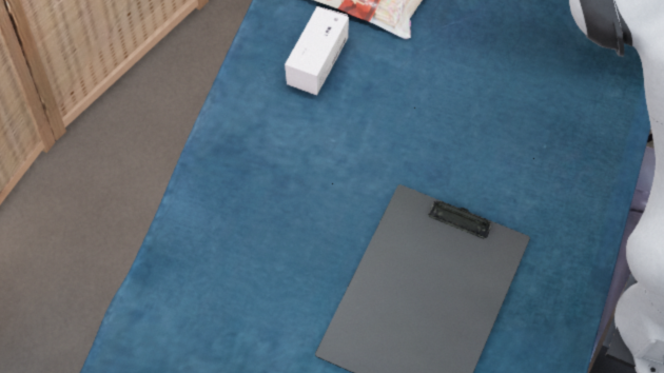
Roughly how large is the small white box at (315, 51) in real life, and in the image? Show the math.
Physical size ~ 14.4 cm
Edges: (297, 87), (337, 11)
Size in pixels = sqrt((337 - 297)**2 + (87 - 11)**2) = 86 px
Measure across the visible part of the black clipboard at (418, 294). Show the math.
Physical size ~ 22.5 cm
Edges: (357, 268), (493, 327)
Size in pixels = sqrt((493 - 357)**2 + (327 - 268)**2) = 148 px
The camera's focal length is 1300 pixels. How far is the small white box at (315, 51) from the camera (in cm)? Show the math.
Depth = focal length * physical size / size in pixels = 1300 * 14.4 / 86 = 217.7 cm
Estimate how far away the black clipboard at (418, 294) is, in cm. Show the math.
Depth = focal length * physical size / size in pixels = 1300 * 22.5 / 148 = 197.6 cm
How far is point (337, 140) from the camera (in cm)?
212.6
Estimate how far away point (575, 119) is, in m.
2.149
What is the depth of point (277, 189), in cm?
207.9
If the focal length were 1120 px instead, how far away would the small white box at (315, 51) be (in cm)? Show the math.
Depth = focal length * physical size / size in pixels = 1120 * 14.4 / 86 = 187.5 cm
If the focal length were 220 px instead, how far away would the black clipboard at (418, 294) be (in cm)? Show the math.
Depth = focal length * physical size / size in pixels = 220 * 22.5 / 148 = 33.4 cm
